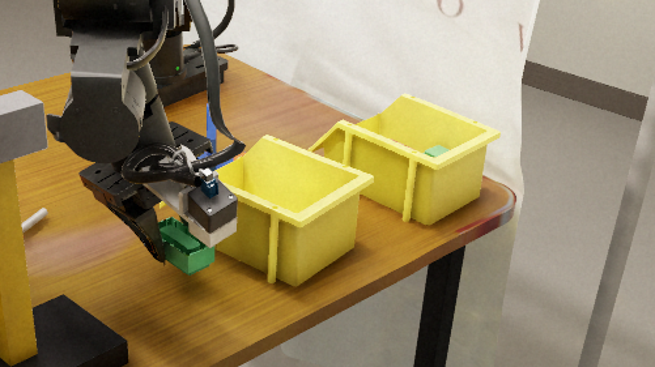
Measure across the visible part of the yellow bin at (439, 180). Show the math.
Actual span: about 17.7 cm
Opposite edges: (332, 127), (480, 187)
Span in the image = sqrt((480 - 332)^2 + (187 - 127)^2) = 160 px
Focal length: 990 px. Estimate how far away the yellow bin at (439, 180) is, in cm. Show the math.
Depth = focal length * actual span / span in the image = 990 * 17.7 / 160 = 109.5 cm
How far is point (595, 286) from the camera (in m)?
2.332
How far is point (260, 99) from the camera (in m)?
1.280
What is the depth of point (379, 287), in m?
0.958
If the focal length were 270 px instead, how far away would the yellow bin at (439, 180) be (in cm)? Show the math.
Depth = focal length * actual span / span in the image = 270 * 17.7 / 160 = 29.9 cm
